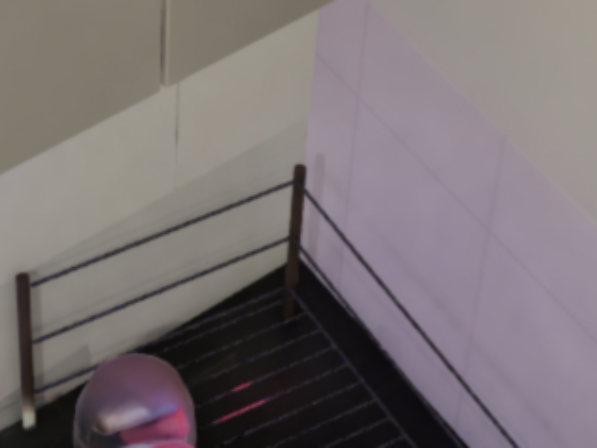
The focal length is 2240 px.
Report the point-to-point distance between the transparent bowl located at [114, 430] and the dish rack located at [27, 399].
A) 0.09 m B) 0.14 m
B) 0.14 m

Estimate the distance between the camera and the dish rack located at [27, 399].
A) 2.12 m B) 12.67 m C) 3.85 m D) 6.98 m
A) 2.12 m

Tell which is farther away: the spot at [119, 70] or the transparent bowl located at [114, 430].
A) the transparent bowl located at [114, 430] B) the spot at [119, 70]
A) the transparent bowl located at [114, 430]

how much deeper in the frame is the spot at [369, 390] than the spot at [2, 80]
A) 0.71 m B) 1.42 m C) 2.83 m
A) 0.71 m

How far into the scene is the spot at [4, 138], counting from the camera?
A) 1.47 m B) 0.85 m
A) 1.47 m

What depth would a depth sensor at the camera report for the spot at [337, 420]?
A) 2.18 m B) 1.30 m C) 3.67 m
A) 2.18 m

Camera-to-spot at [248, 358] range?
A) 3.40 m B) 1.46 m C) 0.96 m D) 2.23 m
D) 2.23 m

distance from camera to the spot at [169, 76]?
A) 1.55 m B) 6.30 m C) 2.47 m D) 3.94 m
A) 1.55 m

